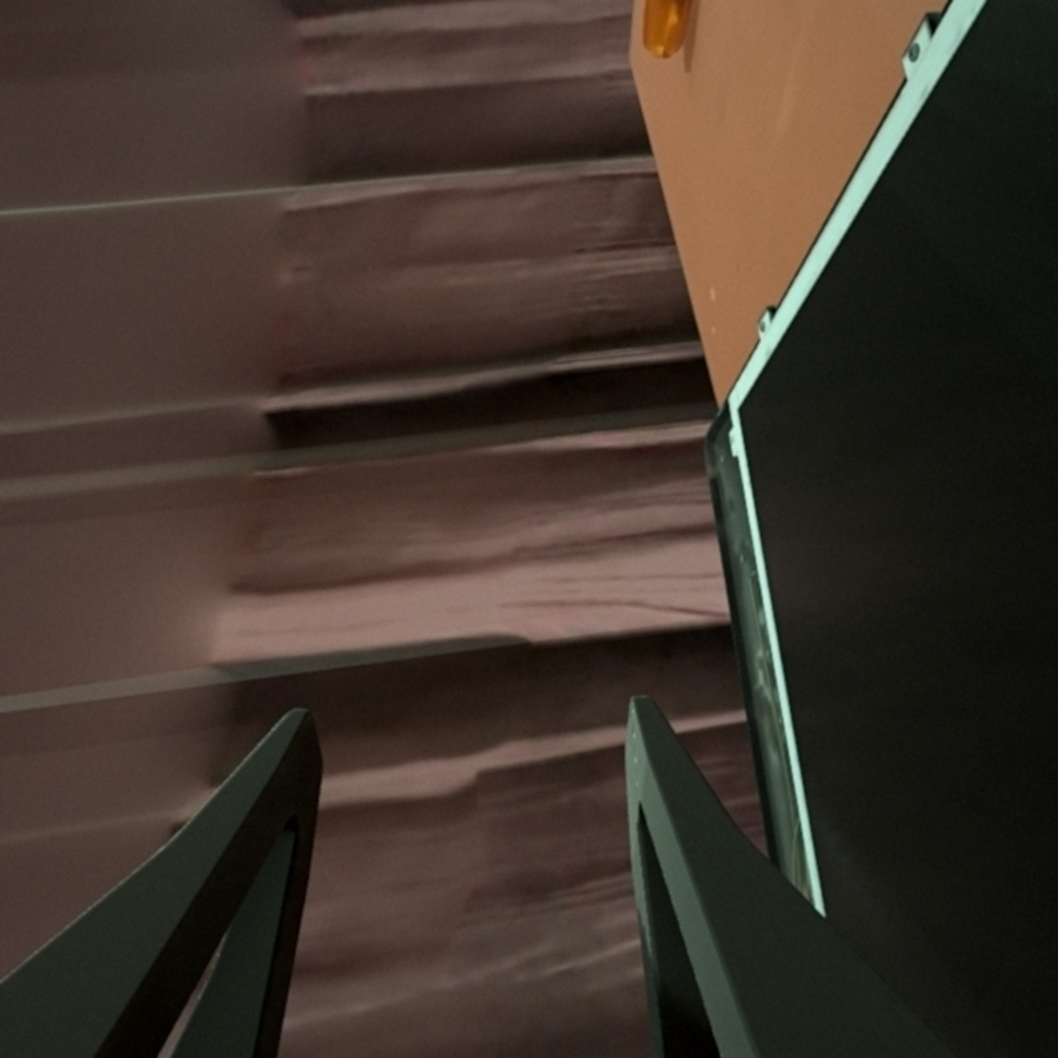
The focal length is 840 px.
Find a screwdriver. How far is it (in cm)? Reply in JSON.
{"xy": [666, 33], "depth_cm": 53.6}
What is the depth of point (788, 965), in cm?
7.6
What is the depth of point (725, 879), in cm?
8.6
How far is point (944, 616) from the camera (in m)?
0.227
